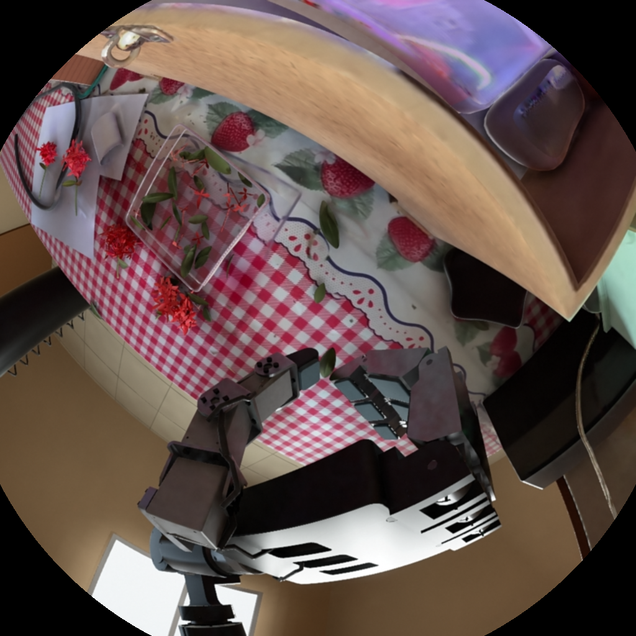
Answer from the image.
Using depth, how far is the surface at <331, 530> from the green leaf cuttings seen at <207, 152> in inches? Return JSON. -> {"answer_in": 10.2}
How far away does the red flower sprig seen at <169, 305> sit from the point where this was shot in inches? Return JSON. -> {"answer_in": 8.0}
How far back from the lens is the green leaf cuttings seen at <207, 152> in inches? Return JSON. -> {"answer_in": 6.3}
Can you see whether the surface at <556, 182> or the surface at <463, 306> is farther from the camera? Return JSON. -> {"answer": "surface at <463, 306>"}
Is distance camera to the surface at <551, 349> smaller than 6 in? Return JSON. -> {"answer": false}
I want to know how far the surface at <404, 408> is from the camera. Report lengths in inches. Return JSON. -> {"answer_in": 6.0}
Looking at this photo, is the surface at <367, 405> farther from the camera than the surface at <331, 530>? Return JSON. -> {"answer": true}
